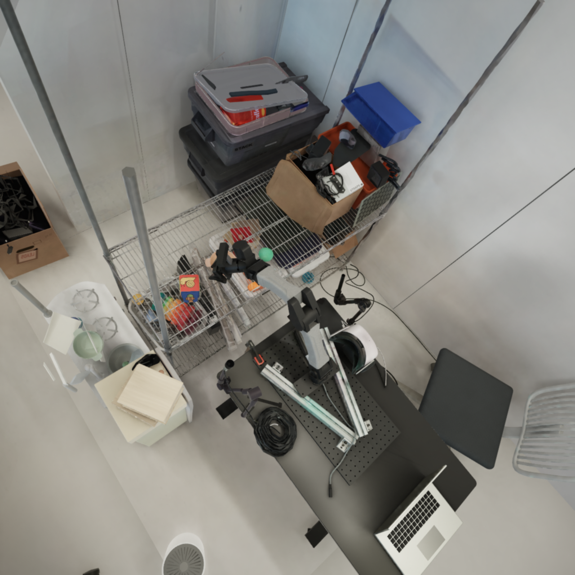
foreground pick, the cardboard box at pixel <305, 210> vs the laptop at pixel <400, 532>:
the laptop
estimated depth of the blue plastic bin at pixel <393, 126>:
1.70m
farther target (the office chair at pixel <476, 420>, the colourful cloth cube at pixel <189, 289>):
the office chair
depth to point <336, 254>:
2.49m
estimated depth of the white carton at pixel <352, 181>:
1.85m
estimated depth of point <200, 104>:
2.00m
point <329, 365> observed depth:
1.51m
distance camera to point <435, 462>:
1.65m
